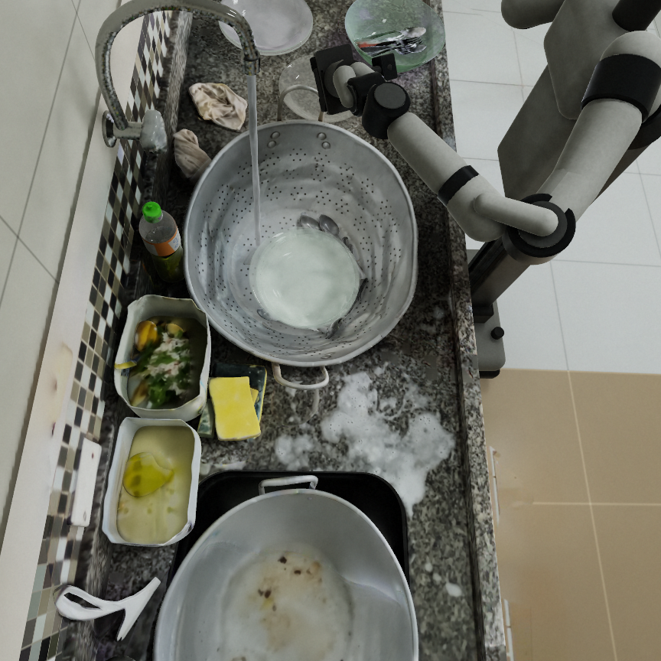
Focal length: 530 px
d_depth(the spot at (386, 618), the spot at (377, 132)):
155mm.
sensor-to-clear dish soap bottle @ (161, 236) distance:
857mm.
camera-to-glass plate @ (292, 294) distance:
1119mm.
